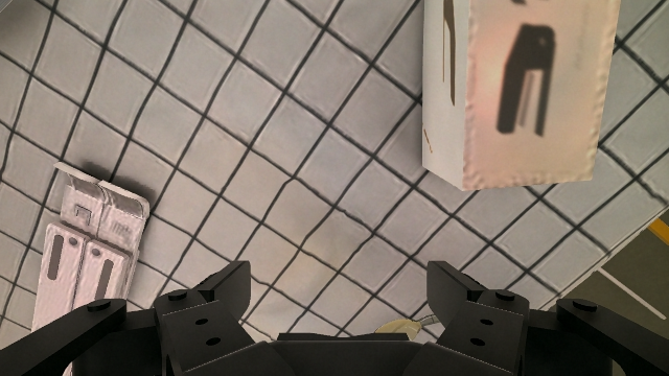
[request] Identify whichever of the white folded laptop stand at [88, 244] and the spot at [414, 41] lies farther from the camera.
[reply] The white folded laptop stand at [88, 244].
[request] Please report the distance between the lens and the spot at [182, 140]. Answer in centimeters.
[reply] About 19.4cm.
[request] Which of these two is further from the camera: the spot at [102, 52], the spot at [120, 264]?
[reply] The spot at [120, 264].
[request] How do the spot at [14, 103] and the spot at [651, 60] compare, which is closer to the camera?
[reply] The spot at [651, 60].
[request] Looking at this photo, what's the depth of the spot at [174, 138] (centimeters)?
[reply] About 19.4cm.
